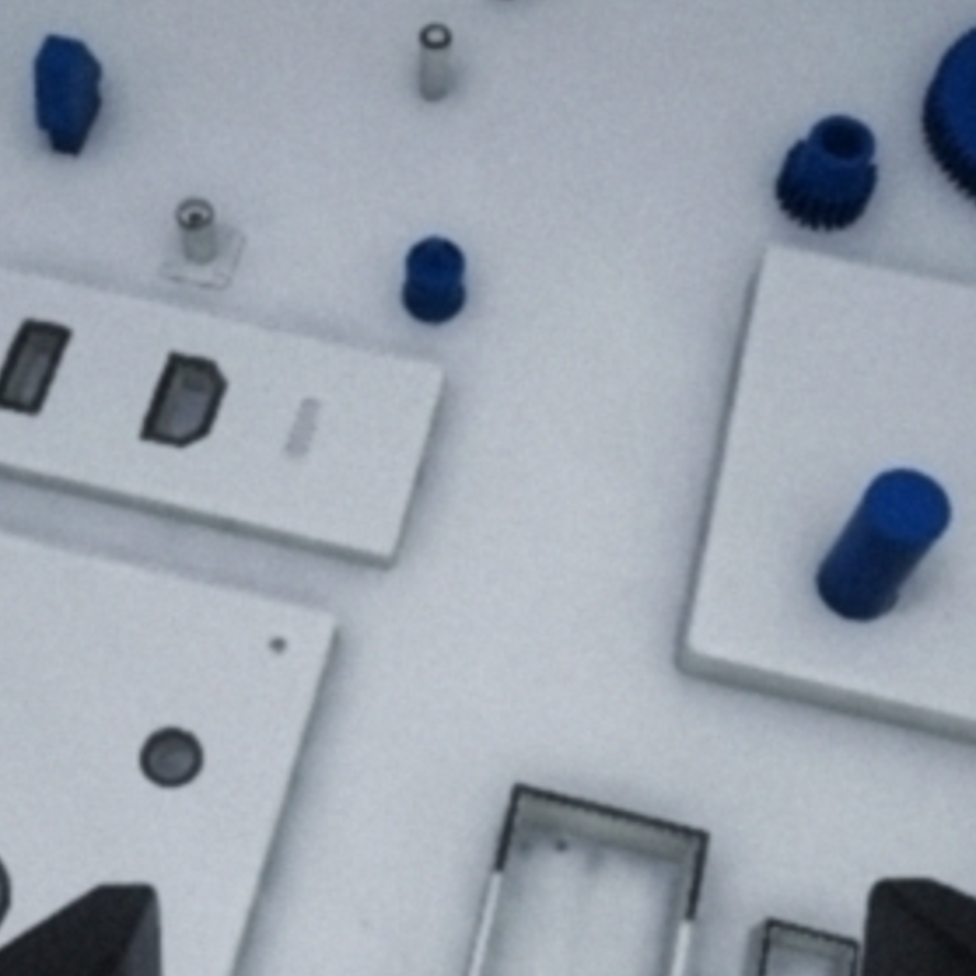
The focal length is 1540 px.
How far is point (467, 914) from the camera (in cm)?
30.6
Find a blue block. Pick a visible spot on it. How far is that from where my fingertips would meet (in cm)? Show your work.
Where the fingertips would meet: pixel (512, 953), depth ≈ 11.1 cm
Blue block: pixel (57, 85), depth ≈ 36.8 cm
Ahead = object depth − fingertip depth = 36.8 − 11.1 = 25.7 cm
Right of the fingertips ≈ -8.6 cm
Down from the fingertips ≈ -14.2 cm
Straight-line distance = √(ahead² + right² + down²) = √(25.7² + (-8.6)² + (-14.2)²) = 30.6 cm
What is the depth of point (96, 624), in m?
0.323
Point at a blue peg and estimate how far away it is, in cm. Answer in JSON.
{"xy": [865, 564], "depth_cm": 29.9}
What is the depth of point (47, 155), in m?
0.386
